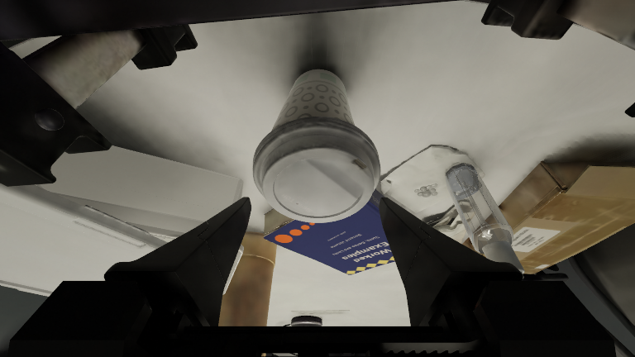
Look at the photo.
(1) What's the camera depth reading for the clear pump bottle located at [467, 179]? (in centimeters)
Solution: About 29.8 centimeters from the camera.
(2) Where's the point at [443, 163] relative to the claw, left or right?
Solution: Right.
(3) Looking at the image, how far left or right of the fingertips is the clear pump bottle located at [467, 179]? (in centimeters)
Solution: I'd say 18.9 centimeters right.
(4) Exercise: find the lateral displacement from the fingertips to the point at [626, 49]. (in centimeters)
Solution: Probably 28.0 centimeters right.
